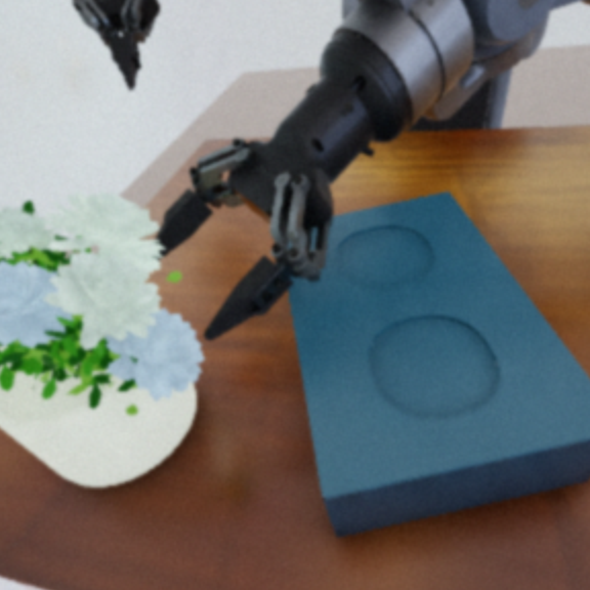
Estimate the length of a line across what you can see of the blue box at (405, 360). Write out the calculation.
Real size ≈ 14.8 cm
Edge pixels: (303, 383), (552, 328)
Size in the image = sqrt((552 - 303)^2 + (383 - 328)^2) = 255 px
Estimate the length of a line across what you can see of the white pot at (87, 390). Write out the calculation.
Real size ≈ 17.1 cm
Edge pixels: (1, 209), (161, 462)
Size in the image = sqrt((161 - 1)^2 + (462 - 209)^2) = 299 px
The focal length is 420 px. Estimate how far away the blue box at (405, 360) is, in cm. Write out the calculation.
Depth = focal length * real size / size in the image = 420 * 14.8 / 255 = 24.4 cm
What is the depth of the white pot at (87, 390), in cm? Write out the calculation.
Depth = focal length * real size / size in the image = 420 * 17.1 / 299 = 24.0 cm
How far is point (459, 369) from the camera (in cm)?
23.8
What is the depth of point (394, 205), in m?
0.353
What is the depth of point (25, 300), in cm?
19.5
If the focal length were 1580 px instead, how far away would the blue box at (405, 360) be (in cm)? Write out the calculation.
Depth = focal length * real size / size in the image = 1580 * 14.8 / 255 = 91.7 cm
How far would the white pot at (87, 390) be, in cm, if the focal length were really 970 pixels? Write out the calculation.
Depth = focal length * real size / size in the image = 970 * 17.1 / 299 = 55.5 cm
